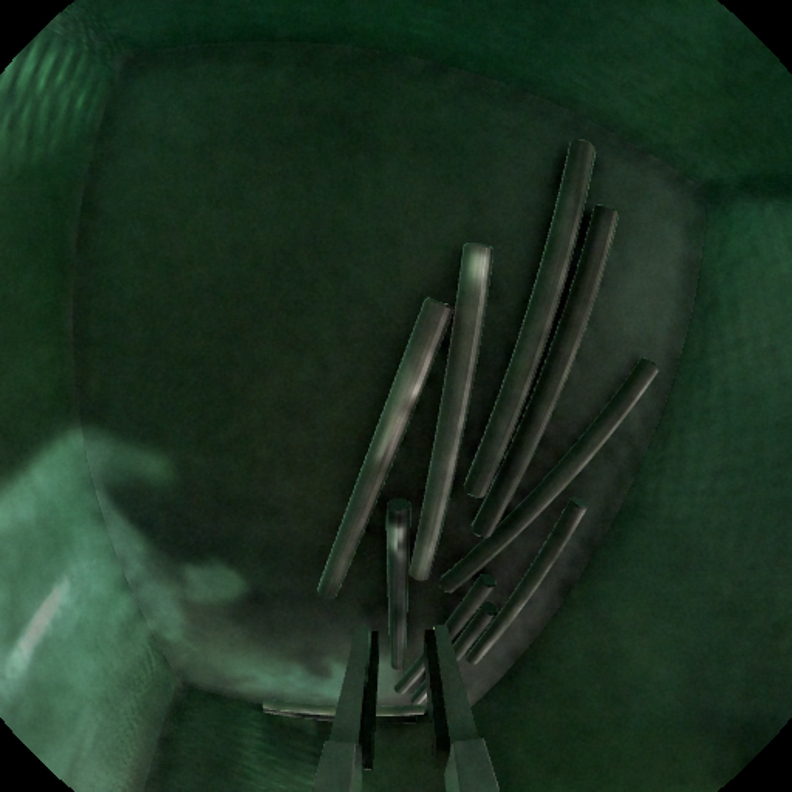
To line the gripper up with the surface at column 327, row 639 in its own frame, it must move 0.016 m down.
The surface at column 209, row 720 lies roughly 0.148 m from the fingertips.
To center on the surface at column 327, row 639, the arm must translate left.
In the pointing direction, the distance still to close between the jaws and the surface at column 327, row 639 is 0.015 m.
